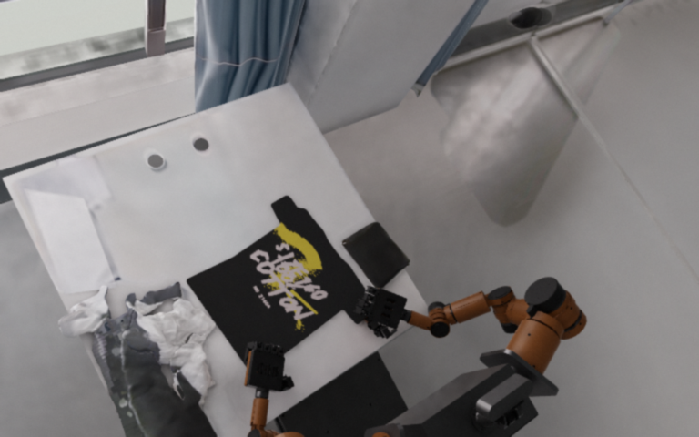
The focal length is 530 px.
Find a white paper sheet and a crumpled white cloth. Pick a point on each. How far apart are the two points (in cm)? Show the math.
White paper sheet: at (75, 233), depth ≈ 190.0 cm
Crumpled white cloth: at (76, 324), depth ≈ 174.8 cm
Difference across the image ≈ 30.6 cm
Depth difference = 190.0 − 174.8 = 15.2 cm
Distance = √(difference across the image² + depth difference²) = √(30.6² + 15.2²) = 34.2 cm
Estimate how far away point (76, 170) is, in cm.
198.7
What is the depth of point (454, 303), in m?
2.08
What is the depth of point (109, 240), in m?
1.93
